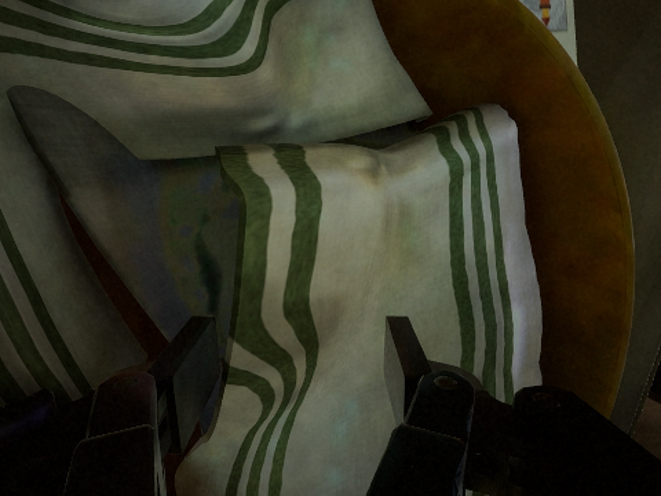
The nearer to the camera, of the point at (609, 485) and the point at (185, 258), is the point at (609, 485).
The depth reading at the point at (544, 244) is 241 millimeters.
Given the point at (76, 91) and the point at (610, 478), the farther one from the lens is the point at (76, 91).
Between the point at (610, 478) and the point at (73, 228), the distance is 177 millimeters.
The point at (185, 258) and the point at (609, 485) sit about 132 millimeters from each other.
